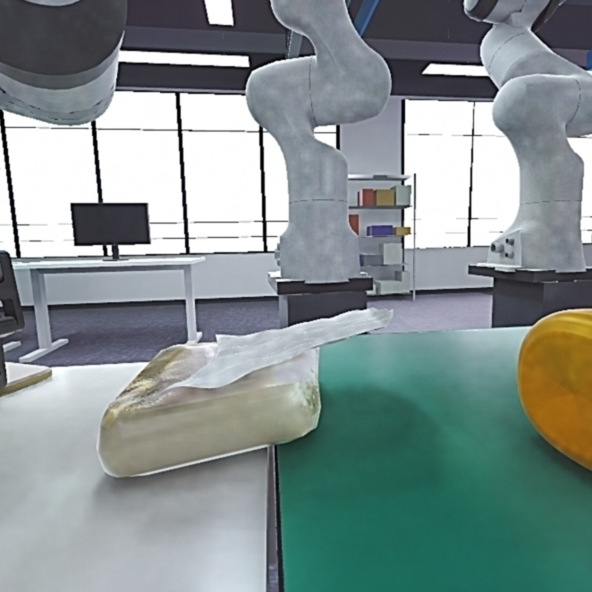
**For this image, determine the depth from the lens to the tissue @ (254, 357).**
23.0 cm

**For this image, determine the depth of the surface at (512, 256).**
74.0 cm

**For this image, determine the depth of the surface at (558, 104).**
63.3 cm

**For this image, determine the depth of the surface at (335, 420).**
22.6 cm

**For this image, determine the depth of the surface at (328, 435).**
21.0 cm

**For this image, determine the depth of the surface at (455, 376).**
29.1 cm

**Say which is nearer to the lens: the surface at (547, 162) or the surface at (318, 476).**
The surface at (318, 476)

